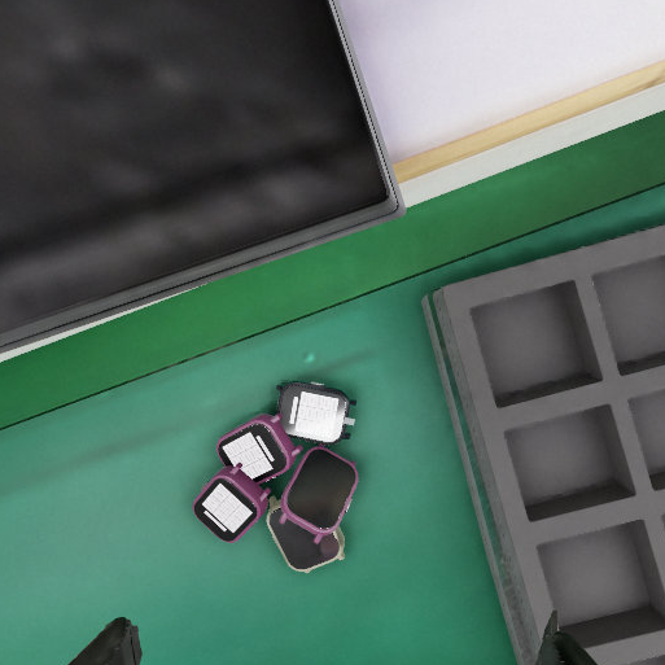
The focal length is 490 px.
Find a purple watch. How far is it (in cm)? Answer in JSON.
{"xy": [235, 513], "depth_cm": 32.1}
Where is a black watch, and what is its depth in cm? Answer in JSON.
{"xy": [324, 411], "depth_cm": 33.0}
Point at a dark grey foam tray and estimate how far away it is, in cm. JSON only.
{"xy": [491, 555], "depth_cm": 31.2}
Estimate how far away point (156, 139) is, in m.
0.068
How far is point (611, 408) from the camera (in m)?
0.262
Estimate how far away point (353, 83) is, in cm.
6.7
